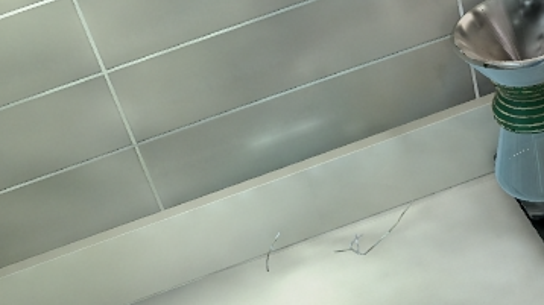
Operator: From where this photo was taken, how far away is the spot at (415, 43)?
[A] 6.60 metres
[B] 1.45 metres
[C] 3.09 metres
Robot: [B]
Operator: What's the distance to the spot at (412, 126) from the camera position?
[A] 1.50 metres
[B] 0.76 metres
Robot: [A]
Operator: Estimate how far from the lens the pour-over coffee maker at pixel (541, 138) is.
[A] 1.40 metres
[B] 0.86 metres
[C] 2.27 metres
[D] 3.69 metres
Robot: [A]
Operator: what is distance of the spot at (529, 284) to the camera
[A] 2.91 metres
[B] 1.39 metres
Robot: [B]
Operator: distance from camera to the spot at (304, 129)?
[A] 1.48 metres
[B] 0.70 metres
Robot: [A]
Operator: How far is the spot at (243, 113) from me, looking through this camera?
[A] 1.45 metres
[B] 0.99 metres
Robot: [A]
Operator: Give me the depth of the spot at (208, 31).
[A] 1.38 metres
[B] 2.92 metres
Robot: [A]
